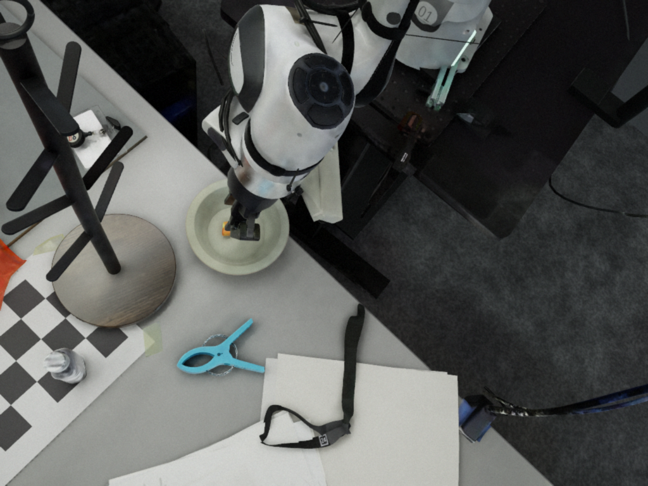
### Looking at this photo, would you say point (x=342, y=262) is nearer to the camera than the small grey bottle @ (x=74, y=368)? Answer yes or no.
no

### Camera-to-point (x=585, y=376) range? Round it.
I'd say 172 centimeters.

### Distance of point (x=80, y=111) from the lens? Round it.
Maybe 85 centimeters.

### Where along the depth axis is point (x=106, y=198), counting from the camera? Round it.
Its depth is about 63 centimeters.

### The stand @ (x=100, y=269) — depth? Round it.
It's roughly 77 centimeters from the lens.

### Give the 3D distance separating the paper sheet @ (x=316, y=474) and point (x=231, y=259). Round it.
The distance is about 34 centimeters.

### distance from camera to the black lanyard @ (x=331, y=433)? Round it.
Close to 77 centimeters.

### How far back from the lens is the blue clip @ (x=236, y=363)? Round it.
Estimated at 76 centimeters.

